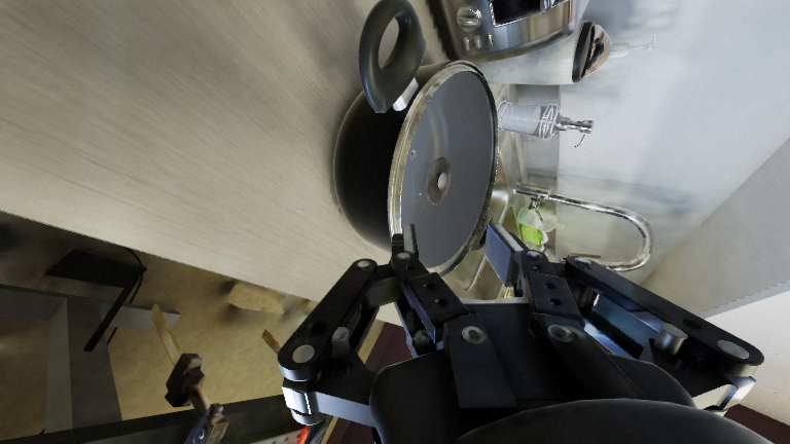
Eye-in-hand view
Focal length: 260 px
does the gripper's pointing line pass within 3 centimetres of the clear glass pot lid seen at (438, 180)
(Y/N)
Y.

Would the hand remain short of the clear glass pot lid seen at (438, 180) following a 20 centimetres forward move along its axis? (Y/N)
N.

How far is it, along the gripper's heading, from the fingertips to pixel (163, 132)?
4.8 centimetres.

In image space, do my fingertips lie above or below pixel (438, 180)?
Below.

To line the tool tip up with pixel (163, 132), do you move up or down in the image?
Up.

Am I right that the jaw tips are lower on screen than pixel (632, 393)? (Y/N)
N.

